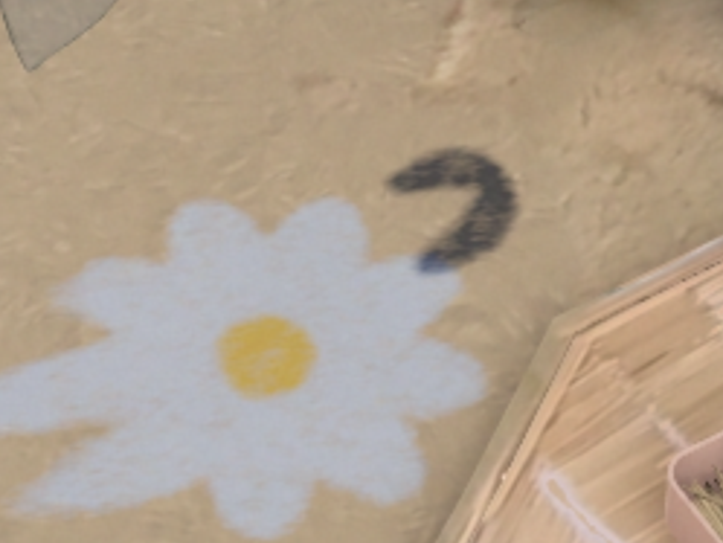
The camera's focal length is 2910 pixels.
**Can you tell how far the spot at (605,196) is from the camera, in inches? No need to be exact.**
approximately 34 inches

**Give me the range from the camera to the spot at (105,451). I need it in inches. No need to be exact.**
approximately 32 inches

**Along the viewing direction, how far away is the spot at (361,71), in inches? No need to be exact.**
approximately 35 inches

